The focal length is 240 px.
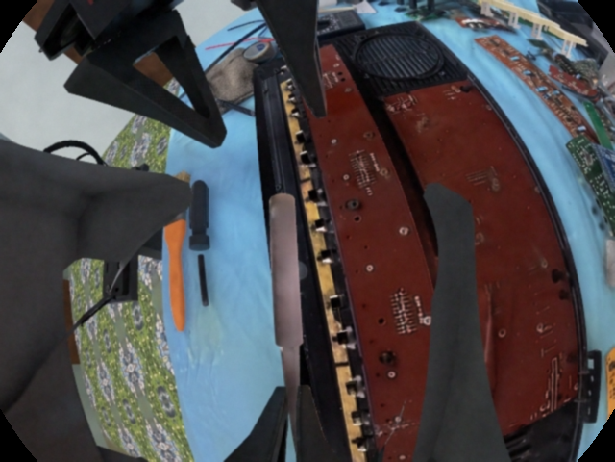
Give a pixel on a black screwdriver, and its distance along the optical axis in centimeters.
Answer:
(196, 204), 22.3 centimeters

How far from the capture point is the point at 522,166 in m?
0.142

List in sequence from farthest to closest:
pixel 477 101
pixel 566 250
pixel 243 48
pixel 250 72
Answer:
pixel 243 48
pixel 250 72
pixel 477 101
pixel 566 250

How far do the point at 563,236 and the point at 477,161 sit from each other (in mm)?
95

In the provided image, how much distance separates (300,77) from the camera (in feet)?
0.233

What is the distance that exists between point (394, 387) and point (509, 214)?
0.484 ft

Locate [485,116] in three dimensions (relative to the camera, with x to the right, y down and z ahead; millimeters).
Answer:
(161, -103, 163)

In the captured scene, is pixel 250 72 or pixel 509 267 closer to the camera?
pixel 509 267

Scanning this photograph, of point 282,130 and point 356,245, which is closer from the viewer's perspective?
point 356,245

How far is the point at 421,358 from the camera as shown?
0.123 meters

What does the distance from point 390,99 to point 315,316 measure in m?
0.200

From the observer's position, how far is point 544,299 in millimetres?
113

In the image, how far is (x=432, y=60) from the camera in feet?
0.660

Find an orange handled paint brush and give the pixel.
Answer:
[177,232]

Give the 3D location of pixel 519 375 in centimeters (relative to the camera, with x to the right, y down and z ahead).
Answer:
(15.1, 10.3, 10.5)

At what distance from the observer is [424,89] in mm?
190

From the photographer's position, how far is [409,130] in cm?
18.4

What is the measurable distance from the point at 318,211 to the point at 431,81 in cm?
18.2

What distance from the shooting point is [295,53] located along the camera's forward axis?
0.198ft
